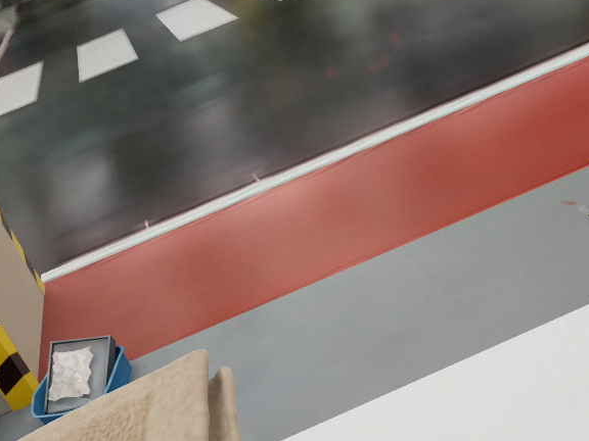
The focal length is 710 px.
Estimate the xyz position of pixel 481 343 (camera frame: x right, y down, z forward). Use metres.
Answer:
(0.453, 0.306, 1.745)

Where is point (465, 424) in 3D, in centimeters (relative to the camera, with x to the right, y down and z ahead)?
(11.5, 13.9, 47.6)

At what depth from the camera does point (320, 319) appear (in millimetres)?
2041

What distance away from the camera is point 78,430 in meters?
0.189

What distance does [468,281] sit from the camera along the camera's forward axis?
1.988 metres

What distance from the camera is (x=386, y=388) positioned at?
5.582 ft

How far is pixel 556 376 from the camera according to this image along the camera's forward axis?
49.1 centimetres

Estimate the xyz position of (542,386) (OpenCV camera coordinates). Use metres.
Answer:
(0.169, 0.115, 0.487)

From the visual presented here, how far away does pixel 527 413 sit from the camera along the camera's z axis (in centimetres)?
46.9

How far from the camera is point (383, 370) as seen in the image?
1763mm

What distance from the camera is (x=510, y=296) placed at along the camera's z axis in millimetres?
1874

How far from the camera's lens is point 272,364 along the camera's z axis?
1917 millimetres
